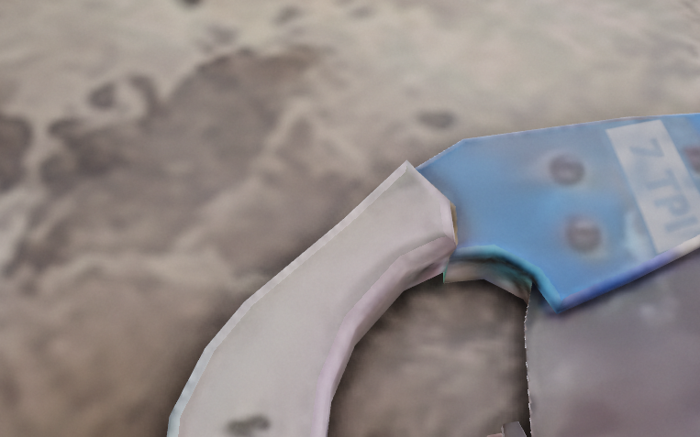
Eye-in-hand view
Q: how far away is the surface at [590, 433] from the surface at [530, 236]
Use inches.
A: Around 1.9 inches.
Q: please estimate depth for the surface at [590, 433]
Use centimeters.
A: About 23.2 centimeters from the camera.
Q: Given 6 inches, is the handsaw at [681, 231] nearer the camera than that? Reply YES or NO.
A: NO
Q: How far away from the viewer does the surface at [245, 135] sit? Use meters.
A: The camera is 0.280 meters from the surface at [245, 135].
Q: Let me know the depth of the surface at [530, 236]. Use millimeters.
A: Roughly 250 millimeters.
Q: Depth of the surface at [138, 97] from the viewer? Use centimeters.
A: It's about 28.3 centimeters away.
